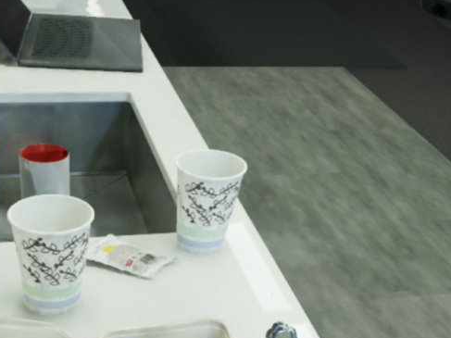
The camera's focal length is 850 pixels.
Query: Longest side of the coffee cup at pixel [203, 175] — how long in cm? No need to be exact. Spell it out.
Result: thirteen centimetres
Query: width of the coffee cup at pixel [203, 175] in cm? No need to be exact. Spell it out.
Result: seven centimetres
Query: Tell me the distance from the camera to the laptop at pixel [72, 33]. Report lengths in cm. No need to be exact. Spell it out.
Result: one hundred seventy-nine centimetres
